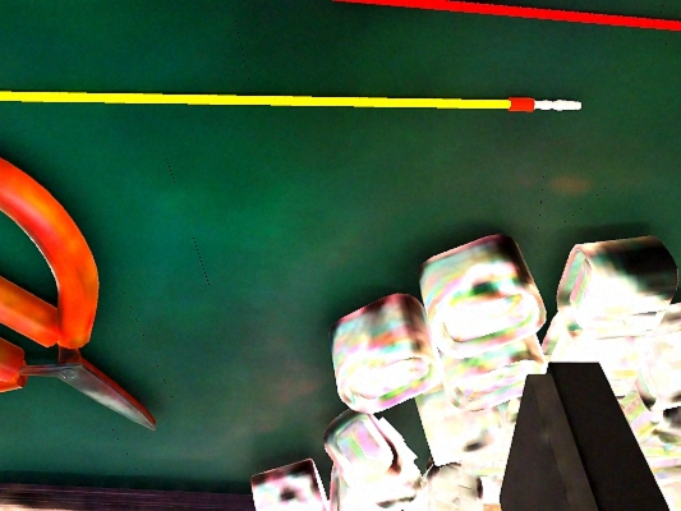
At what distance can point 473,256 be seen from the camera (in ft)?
0.69

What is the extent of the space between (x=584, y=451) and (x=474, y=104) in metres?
0.11

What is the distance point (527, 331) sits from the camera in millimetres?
210

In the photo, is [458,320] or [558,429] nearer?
[558,429]

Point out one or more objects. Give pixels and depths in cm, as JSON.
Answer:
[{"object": "white connector shell", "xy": [459, 299], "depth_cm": 20.3}, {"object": "yellow wire", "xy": [423, 102], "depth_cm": 18.0}, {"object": "red wire", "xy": [676, 26], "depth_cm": 17.6}, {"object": "white plastic cap", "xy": [382, 341], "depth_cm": 21.7}, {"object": "orange-handled scissors", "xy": [68, 257], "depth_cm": 18.8}]

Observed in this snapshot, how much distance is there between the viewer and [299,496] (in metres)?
0.27

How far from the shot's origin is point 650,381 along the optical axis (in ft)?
0.79

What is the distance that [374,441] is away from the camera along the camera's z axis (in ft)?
0.83

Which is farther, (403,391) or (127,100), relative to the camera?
(403,391)

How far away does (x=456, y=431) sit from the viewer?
0.23 meters

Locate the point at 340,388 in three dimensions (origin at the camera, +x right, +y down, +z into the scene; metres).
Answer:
(0.000, 0.037, 0.218)

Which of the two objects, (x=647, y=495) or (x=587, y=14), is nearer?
(x=647, y=495)

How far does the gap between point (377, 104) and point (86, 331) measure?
100 millimetres

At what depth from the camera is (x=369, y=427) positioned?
10.73 inches

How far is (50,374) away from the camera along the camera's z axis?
0.22 m

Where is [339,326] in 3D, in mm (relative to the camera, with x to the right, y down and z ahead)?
(0, 21, 230)

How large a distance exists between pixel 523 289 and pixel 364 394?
0.184 feet
